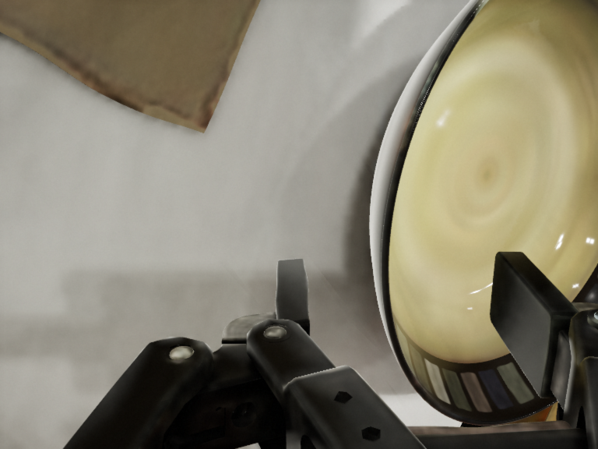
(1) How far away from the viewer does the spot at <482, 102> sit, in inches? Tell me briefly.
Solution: 10.5 inches or so.
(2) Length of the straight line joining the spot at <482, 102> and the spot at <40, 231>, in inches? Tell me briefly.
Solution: Just about 7.4 inches.
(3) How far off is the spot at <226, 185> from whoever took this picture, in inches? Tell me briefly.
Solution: Looks like 9.0 inches.
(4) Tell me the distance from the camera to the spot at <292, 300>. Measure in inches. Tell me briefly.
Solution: Roughly 5.5 inches from the viewpoint.
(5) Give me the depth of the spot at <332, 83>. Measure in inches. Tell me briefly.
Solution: 9.5 inches.
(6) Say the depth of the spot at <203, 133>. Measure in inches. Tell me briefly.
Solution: The camera is 8.6 inches from the spot at <203, 133>.
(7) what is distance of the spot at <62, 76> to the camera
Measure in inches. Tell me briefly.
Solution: Somewhere near 7.4 inches.
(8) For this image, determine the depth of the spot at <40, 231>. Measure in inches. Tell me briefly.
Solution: It's 7.7 inches away.
